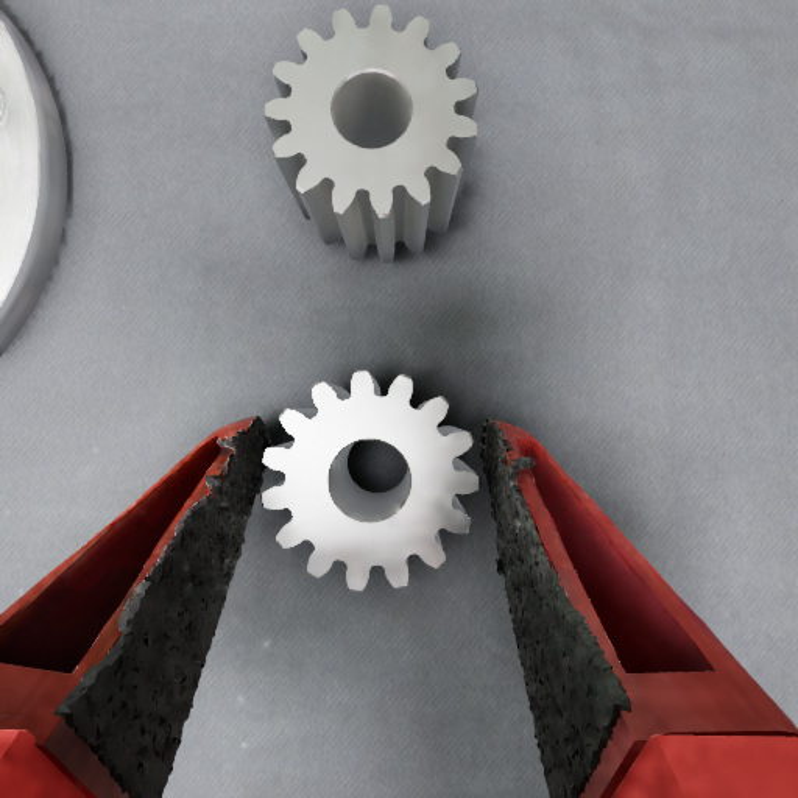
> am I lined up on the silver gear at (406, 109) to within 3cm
no
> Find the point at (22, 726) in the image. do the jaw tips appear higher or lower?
In the image, the jaw tips appear higher than the point at (22, 726).
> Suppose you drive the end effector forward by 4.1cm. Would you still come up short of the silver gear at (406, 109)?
no
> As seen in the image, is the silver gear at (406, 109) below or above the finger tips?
The silver gear at (406, 109) appears above the finger tips in the image.
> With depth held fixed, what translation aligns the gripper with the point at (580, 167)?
Correction is 5.2cm right and 5.8cm up.
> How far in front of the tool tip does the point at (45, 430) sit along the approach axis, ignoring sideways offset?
0.7cm from the fingertips.
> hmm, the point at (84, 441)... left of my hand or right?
Left!
